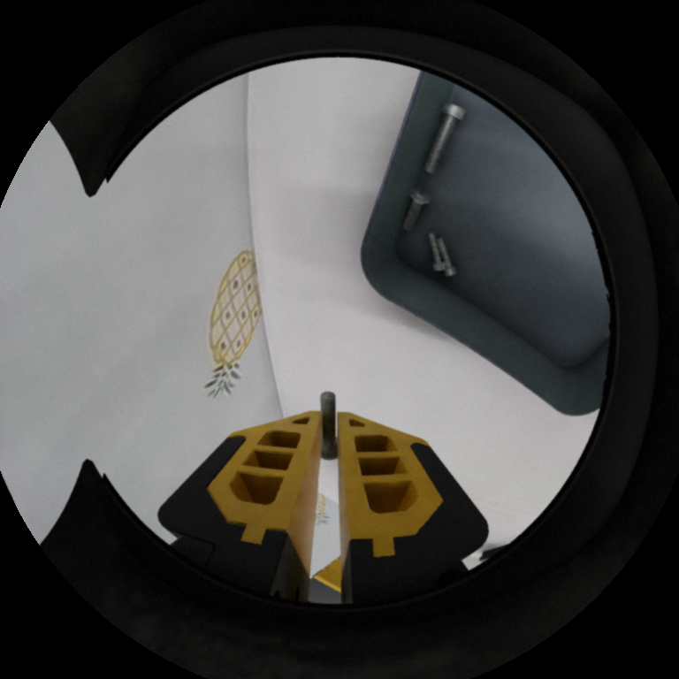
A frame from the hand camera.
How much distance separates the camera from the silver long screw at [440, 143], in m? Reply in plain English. The silver long screw at [440, 143] sits about 0.102 metres away.
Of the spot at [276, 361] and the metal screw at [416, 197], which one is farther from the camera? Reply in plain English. The spot at [276, 361].
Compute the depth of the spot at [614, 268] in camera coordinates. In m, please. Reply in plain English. Roughly 0.008 metres from the viewpoint.
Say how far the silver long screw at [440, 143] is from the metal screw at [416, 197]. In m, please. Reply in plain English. Around 0.037 metres, point to point.
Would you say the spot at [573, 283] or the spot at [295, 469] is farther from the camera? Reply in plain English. the spot at [573, 283]
